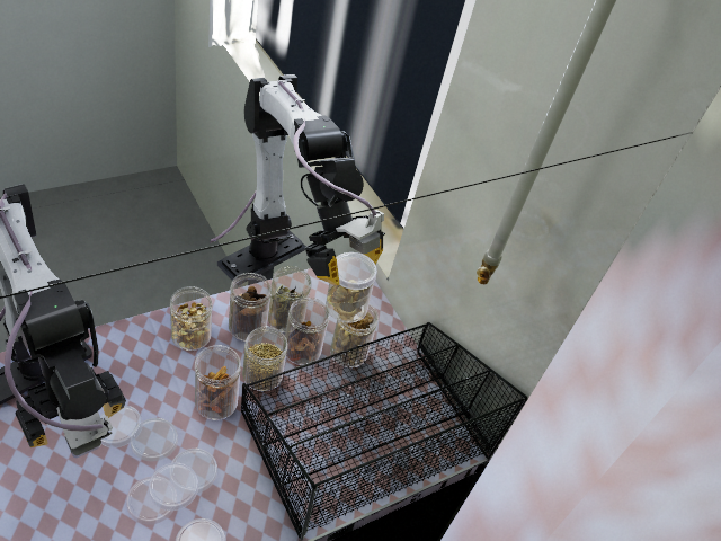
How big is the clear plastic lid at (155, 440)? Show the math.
True size ≈ 8.6 cm
Edges: (144, 460), (167, 420)
Size in the image = √((167 − 144)² + (460 − 420)²) = 46 px
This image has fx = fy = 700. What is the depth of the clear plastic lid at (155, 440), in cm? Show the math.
Depth = focal length × true size / size in the image = 700 × 8.6 / 46 = 130.9 cm
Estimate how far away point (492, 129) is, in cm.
118.2
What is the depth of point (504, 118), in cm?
115.0
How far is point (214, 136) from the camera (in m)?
2.535
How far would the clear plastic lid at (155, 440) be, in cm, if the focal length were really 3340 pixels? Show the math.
Depth = focal length × true size / size in the image = 3340 × 8.6 / 46 = 624.4 cm
